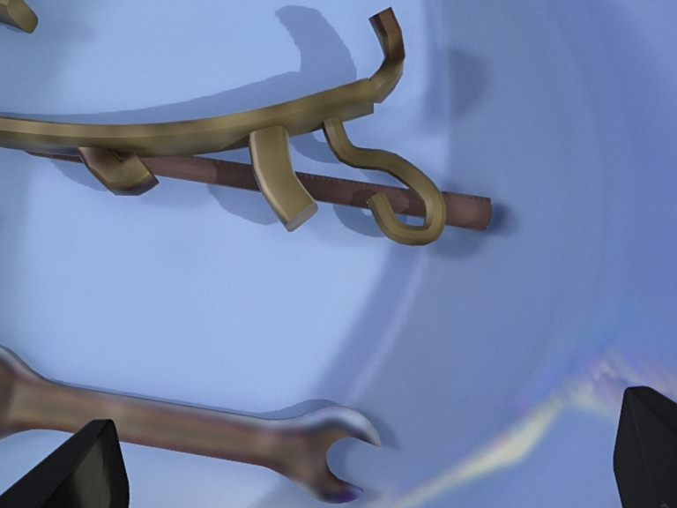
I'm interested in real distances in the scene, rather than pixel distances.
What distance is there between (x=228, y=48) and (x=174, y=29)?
0.058 feet

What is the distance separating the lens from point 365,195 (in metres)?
0.243

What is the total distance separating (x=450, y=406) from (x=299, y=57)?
112 millimetres

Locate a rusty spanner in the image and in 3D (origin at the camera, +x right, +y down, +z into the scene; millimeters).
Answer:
[7,406], at (-95, 44, 243)

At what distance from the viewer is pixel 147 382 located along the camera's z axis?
0.247 meters

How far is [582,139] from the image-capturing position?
250mm

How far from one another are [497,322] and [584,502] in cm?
5.6

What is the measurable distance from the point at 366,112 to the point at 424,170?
0.025m

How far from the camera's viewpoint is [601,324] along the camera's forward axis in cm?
23.9

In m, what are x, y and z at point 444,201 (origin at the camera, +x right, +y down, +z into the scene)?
(0.030, -0.015, 0.241)

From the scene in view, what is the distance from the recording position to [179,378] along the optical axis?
0.811 feet

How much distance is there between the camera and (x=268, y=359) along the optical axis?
247 mm

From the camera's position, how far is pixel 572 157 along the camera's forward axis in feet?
0.822

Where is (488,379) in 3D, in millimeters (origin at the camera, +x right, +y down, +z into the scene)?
(43, 36, 245)

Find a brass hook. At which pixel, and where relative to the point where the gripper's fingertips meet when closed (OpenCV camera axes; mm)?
(293,208), offset (-16, -37, 116)

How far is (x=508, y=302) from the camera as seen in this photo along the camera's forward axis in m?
0.247
